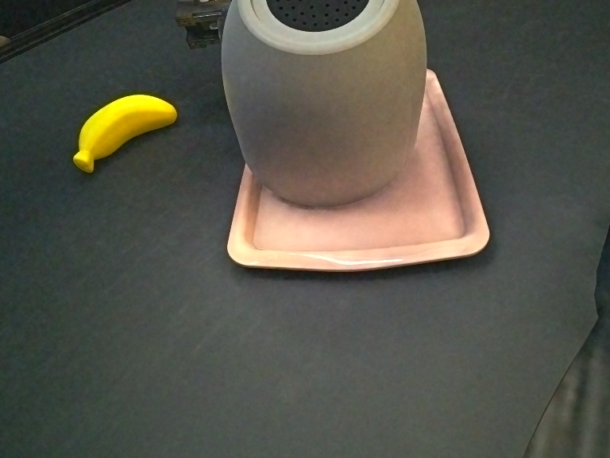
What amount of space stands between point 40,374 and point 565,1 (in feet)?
1.88

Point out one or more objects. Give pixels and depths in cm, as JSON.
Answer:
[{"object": "yellow banana", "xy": [152, 110], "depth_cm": 36.3}]

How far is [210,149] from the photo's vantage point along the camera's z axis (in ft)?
1.13

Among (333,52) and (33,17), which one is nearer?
(333,52)

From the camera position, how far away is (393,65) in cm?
18.8

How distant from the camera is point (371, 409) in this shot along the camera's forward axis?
0.18 meters

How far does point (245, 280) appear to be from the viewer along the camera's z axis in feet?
0.80

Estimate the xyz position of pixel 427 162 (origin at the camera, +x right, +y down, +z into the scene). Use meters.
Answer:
(0.085, -0.046, 0.287)

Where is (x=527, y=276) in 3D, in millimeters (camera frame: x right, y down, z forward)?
(117, 25, 216)

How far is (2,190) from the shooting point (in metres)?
0.35

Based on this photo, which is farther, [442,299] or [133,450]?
[442,299]

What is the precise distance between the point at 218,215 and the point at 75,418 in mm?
142

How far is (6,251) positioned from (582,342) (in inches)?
14.00

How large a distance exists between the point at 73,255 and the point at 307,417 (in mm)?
196

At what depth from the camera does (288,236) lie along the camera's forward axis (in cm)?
25.8

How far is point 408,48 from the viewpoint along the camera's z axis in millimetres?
191

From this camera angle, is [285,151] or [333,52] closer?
[333,52]

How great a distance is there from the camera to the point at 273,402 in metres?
0.19
